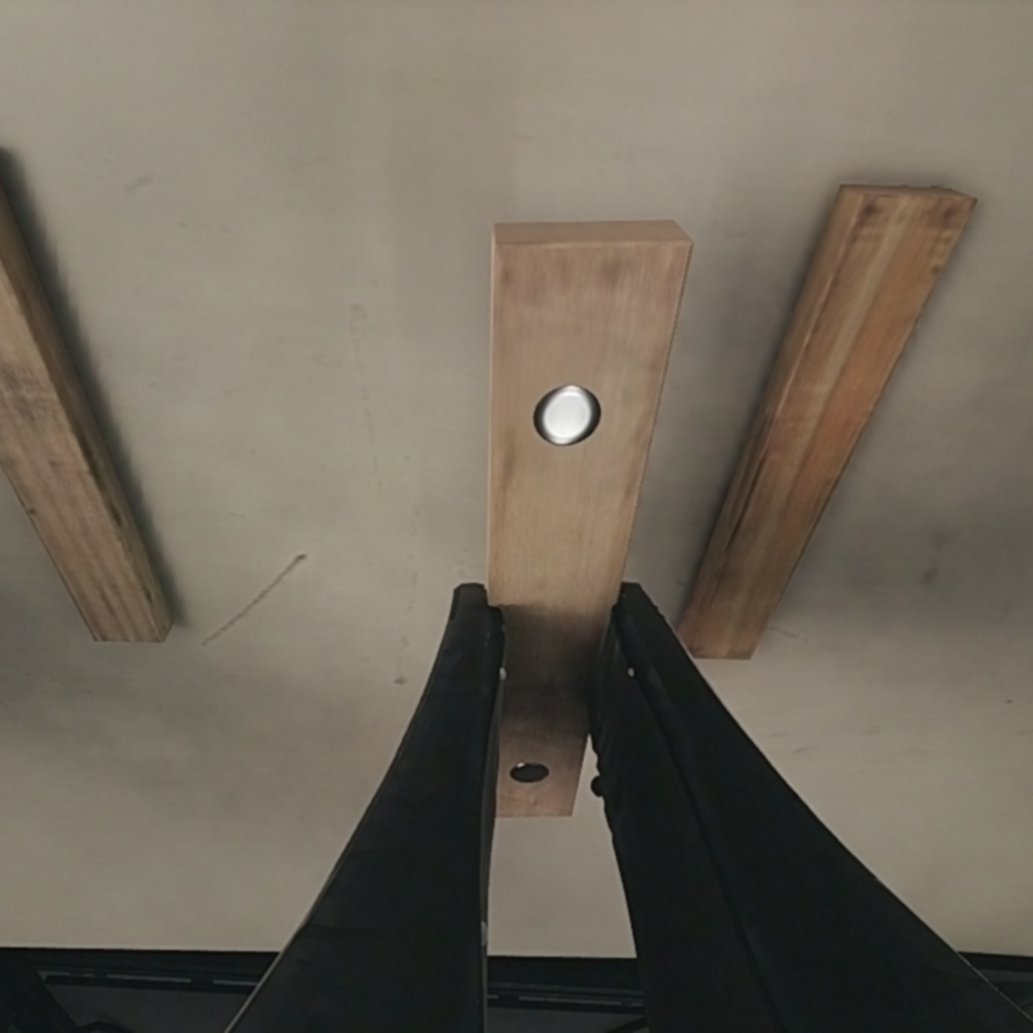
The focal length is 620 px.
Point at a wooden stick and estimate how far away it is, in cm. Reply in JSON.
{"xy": [583, 441], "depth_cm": 6.7}
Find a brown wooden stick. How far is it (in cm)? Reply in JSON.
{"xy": [911, 236], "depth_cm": 9.6}
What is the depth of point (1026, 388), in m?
0.120
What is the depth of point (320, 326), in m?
0.113
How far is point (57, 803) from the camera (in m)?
0.224
